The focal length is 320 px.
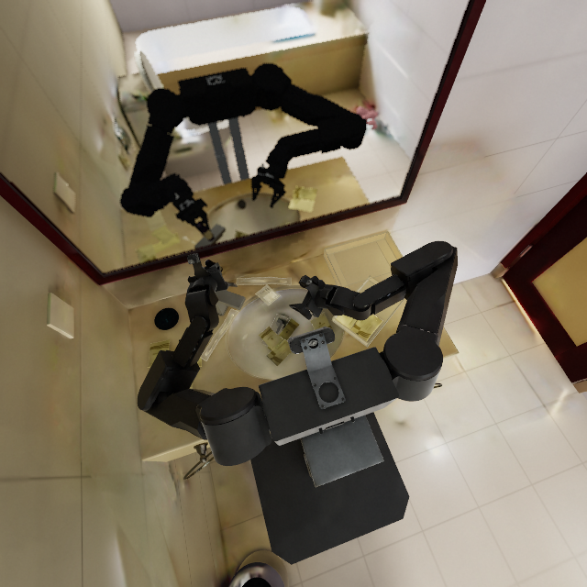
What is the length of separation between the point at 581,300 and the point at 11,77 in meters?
2.245

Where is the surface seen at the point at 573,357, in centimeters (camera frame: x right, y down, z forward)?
(150.5, 34.2, 173.3)

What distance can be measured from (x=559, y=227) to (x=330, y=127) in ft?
4.997

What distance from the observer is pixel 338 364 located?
66.9 cm

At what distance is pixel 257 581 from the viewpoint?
1419mm

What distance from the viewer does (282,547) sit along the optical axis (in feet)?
4.231

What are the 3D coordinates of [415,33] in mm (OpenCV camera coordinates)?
(259, -550, 682)

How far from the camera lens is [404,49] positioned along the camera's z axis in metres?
0.702

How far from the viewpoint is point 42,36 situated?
50.9cm

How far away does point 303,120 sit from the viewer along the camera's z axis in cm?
77.2

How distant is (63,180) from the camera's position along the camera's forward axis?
2.345ft

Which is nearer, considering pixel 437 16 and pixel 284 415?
pixel 284 415

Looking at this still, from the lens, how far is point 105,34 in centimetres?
53.1

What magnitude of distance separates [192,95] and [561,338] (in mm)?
2129

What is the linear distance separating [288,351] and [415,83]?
0.928m

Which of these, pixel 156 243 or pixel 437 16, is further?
pixel 156 243

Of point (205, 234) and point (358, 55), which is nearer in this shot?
point (358, 55)
